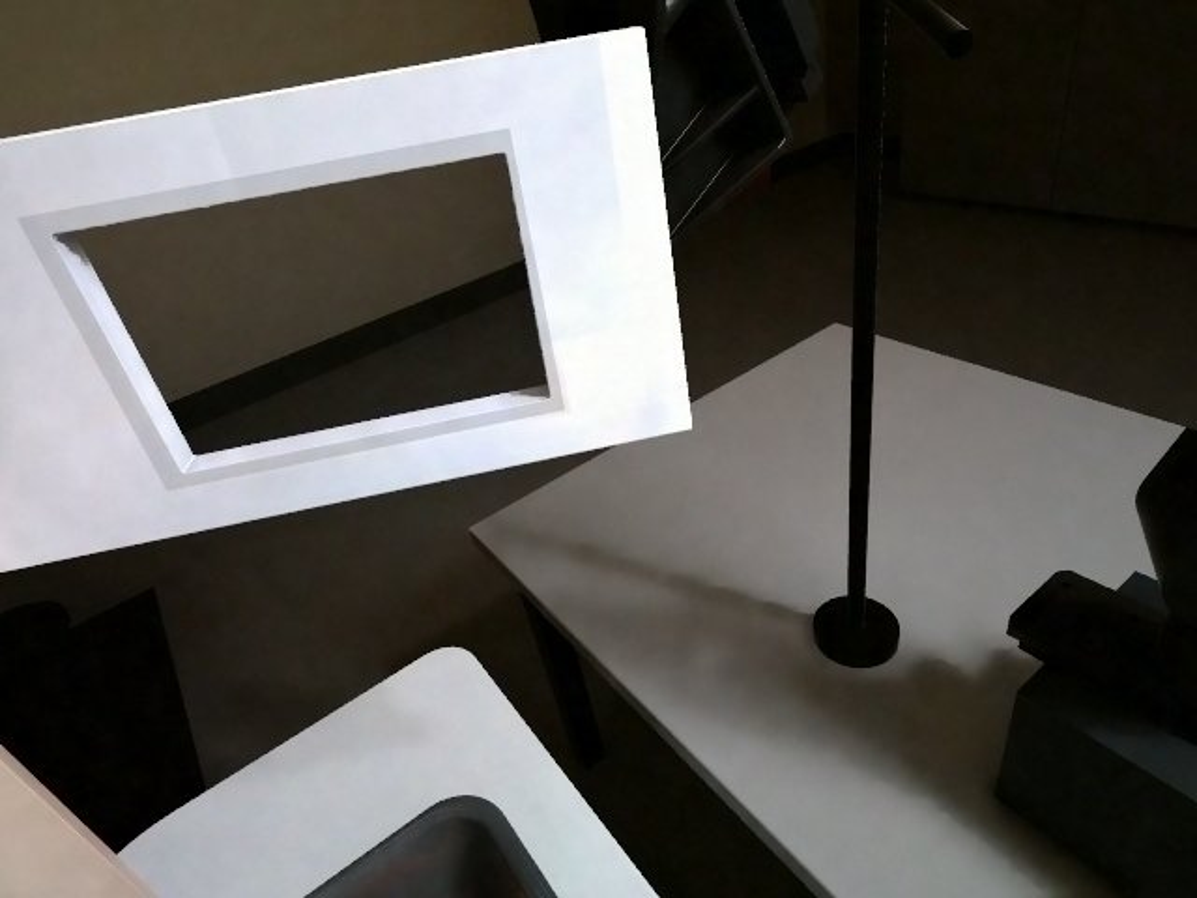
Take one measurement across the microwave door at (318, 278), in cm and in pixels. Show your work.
Actual size ≈ 12.3 cm
Endpoints: (284, 88), (357, 497)
Apparent size = √((357 - 284)² + (497 - 88)²) = 415 px
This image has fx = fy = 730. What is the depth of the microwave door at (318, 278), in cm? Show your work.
Distance = focal length × actual size / apparent size = 730 × 12.3 / 415 = 21.6 cm
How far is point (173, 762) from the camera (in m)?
1.183
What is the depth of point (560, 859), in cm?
39.6
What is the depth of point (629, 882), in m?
0.380
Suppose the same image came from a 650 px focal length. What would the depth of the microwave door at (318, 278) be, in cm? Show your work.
Distance = focal length × actual size / apparent size = 650 × 12.3 / 415 = 19.3 cm
